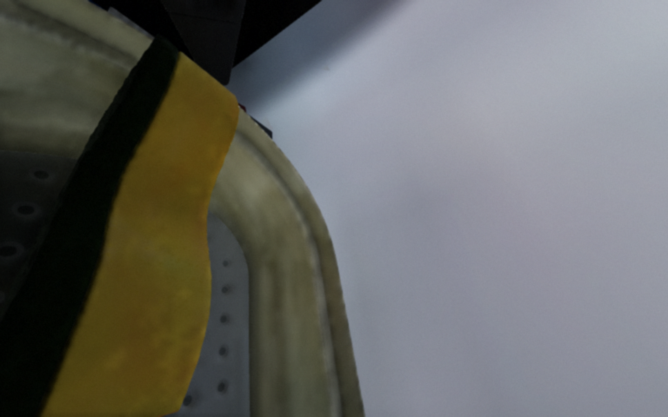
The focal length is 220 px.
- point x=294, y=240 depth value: 0.16 metres
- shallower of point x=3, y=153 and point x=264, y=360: point x=3, y=153
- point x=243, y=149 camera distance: 0.14 metres
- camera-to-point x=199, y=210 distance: 0.07 metres
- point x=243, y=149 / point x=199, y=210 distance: 0.08 metres
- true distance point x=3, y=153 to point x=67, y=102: 0.03 metres
